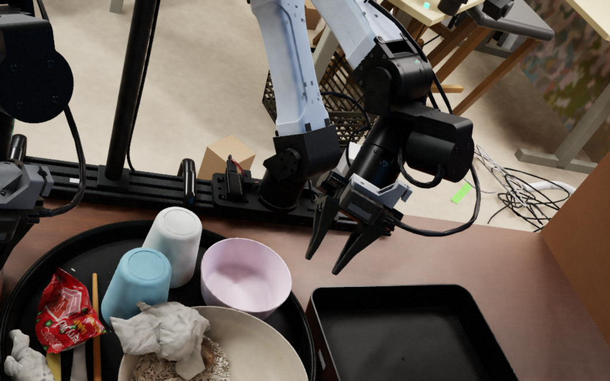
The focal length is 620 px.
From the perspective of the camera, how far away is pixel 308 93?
83.9 cm

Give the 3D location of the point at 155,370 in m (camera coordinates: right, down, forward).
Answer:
(-0.164, 0.197, 0.672)

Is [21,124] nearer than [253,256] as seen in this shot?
No

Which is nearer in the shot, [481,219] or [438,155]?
[438,155]

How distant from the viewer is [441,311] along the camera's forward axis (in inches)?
36.53

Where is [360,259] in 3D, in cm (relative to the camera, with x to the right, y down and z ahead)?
(8.5, 10.8, 95.5)

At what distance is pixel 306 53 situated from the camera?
838 mm

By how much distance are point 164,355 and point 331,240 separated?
370 mm

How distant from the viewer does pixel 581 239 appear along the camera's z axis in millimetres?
1094

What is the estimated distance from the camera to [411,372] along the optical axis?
0.823m

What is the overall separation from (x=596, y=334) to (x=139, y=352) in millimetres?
761

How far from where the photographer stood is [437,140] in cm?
69.3

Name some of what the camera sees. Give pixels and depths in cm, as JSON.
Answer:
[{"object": "brown wooden chopstick", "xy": [98, 372], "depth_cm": 66.2}, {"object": "white crumpled tissue", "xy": [179, 341], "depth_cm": 66.2}, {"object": "red snack wrapper", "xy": [59, 299], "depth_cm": 69.9}, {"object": "pink bowl", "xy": [261, 277], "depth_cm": 84.2}]

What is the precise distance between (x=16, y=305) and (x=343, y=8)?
503 mm

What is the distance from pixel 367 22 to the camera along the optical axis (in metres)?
0.717

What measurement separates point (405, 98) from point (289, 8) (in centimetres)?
21.6

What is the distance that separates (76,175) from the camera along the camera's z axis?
85.1 cm

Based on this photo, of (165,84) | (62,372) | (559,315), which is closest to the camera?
(62,372)
